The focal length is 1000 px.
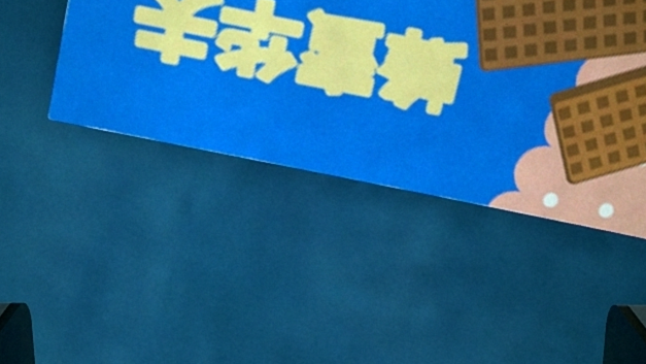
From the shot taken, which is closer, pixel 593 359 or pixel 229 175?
pixel 229 175

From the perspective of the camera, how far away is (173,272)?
0.28 metres

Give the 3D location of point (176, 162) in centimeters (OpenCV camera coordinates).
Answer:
(-4.0, -0.5, 27.4)

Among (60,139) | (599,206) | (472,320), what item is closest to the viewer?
(599,206)

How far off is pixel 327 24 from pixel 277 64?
0.01m

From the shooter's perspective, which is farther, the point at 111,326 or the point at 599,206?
the point at 111,326

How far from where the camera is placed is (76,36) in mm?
221

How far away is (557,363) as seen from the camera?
299 millimetres

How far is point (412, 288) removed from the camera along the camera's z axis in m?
0.29

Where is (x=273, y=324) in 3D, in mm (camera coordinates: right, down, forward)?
(-14, 41, 289)

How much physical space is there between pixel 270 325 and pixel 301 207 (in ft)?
0.12

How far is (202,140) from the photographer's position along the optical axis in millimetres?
230

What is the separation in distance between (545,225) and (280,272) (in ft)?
0.25

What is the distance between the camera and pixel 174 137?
0.23m

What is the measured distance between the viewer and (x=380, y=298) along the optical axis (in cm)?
28.9

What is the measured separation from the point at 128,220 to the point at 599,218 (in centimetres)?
12.5

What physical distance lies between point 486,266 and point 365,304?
0.120ft

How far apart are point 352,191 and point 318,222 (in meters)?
0.01

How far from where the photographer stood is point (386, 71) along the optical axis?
9.02 inches

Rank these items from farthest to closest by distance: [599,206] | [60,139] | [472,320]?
[472,320], [60,139], [599,206]

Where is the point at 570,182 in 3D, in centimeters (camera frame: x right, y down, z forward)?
(5.9, 0.0, 24.0)

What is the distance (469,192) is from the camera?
238mm
